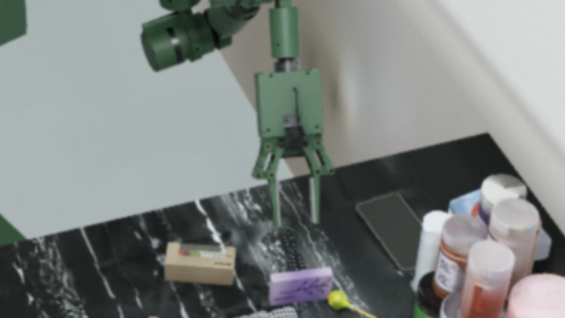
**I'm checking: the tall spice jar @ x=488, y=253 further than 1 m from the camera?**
Yes

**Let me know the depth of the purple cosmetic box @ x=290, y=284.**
2.38 m

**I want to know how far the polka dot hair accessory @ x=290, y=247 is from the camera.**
2.47 m

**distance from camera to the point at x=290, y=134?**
2.38 m

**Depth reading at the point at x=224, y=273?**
2.41 m

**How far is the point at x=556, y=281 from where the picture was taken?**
2.23 m

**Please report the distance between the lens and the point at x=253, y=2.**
2.38 m

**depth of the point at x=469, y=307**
2.21 m

